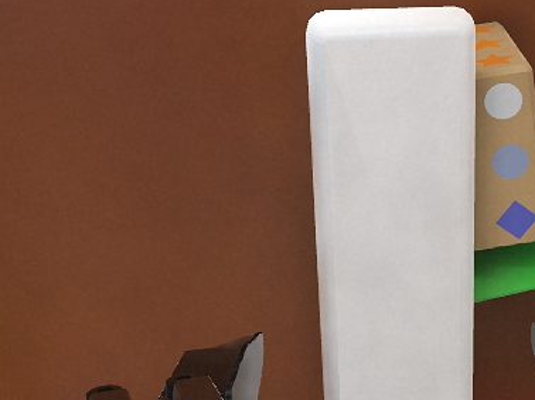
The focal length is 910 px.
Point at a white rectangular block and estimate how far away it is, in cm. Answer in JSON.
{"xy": [412, 139], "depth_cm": 23.0}
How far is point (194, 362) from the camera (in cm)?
18.3
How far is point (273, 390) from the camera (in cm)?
32.9
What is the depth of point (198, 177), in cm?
30.3
